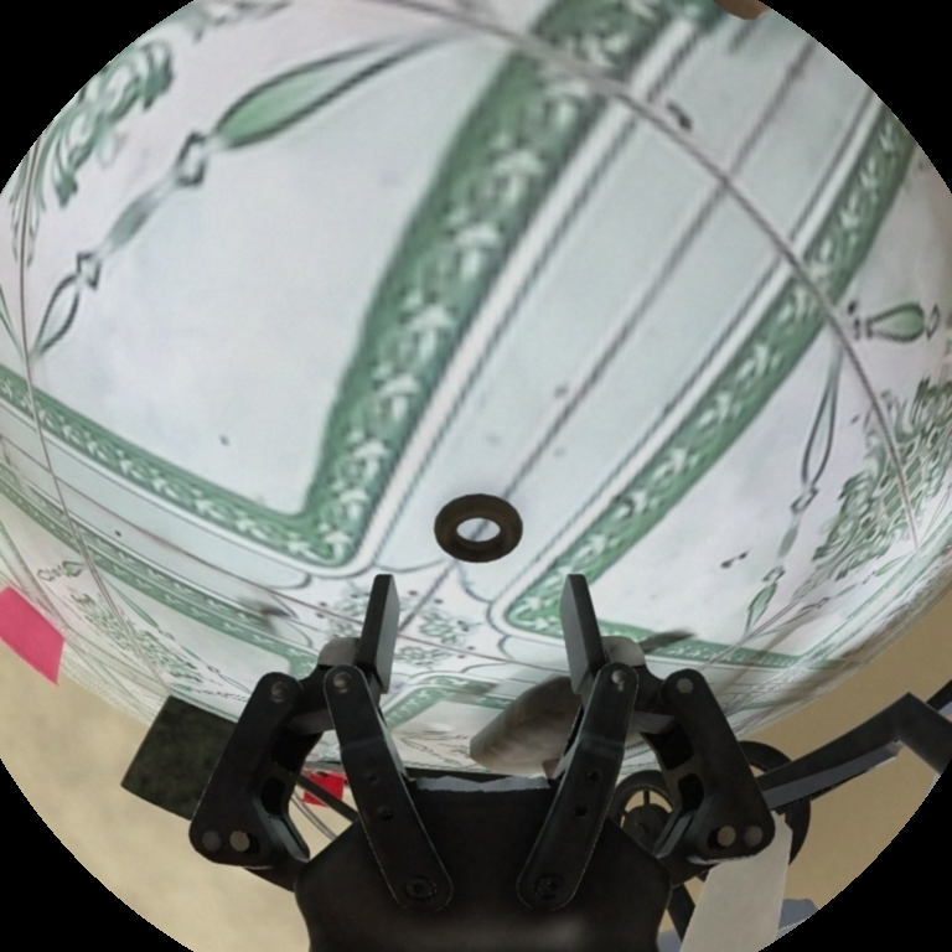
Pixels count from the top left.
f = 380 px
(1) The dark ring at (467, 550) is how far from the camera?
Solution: 17.4 cm.
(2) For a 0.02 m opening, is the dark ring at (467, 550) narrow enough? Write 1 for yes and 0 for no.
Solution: 0
